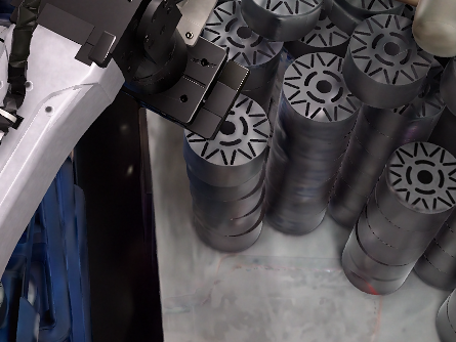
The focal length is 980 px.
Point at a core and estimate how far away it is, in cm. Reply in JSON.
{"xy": [304, 104], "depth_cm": 86.8}
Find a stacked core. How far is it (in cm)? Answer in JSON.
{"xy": [305, 172], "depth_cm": 94.7}
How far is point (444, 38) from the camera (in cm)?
82.2
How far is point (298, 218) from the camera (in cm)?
104.0
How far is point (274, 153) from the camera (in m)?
0.963
